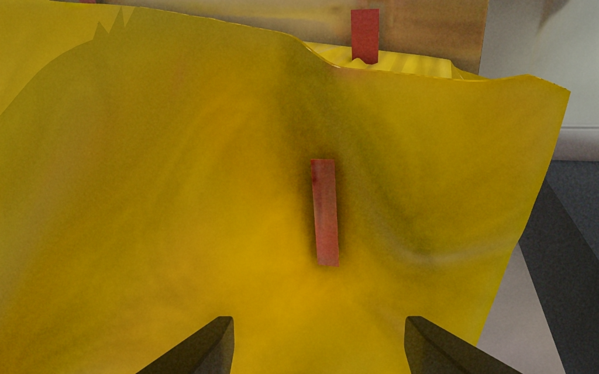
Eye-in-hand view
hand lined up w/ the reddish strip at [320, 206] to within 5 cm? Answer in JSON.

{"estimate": true}

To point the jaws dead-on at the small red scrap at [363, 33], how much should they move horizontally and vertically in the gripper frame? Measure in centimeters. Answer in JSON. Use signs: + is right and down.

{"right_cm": 1.7, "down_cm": -9.1}

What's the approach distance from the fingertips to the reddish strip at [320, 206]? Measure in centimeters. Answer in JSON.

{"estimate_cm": 5.4}

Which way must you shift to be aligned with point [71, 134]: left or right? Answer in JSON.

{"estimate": "left"}

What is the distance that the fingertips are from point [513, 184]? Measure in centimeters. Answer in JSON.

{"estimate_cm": 7.1}

